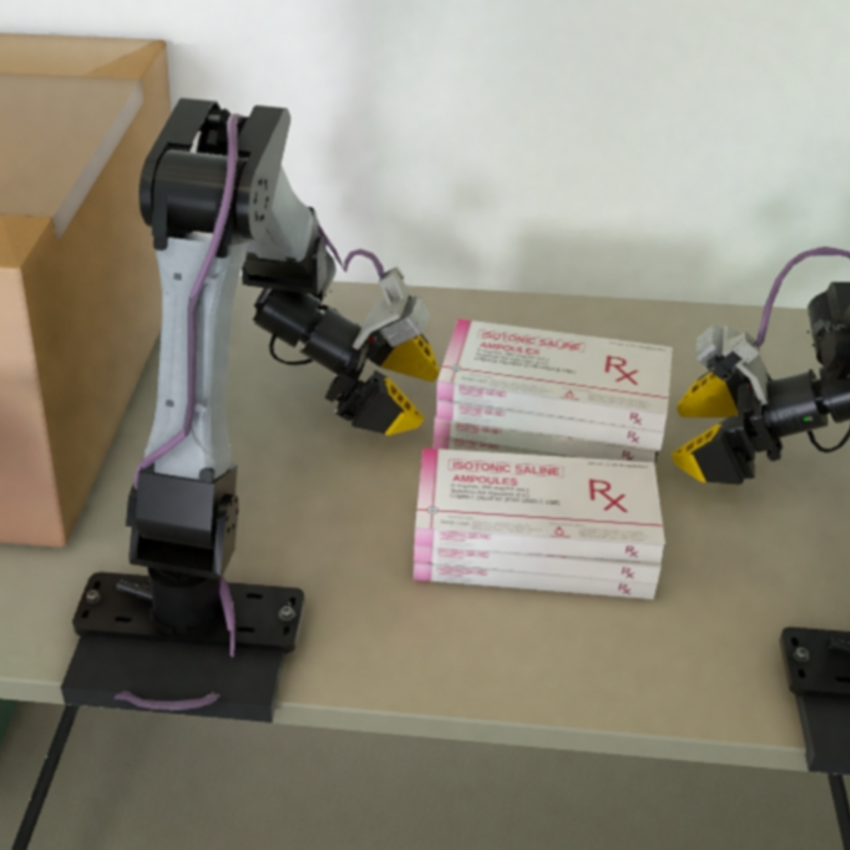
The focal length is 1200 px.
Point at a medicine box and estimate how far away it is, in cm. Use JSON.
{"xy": [554, 524], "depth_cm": 108.6}
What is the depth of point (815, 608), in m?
1.100
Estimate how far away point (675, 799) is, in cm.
179.3
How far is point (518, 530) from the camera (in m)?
1.080
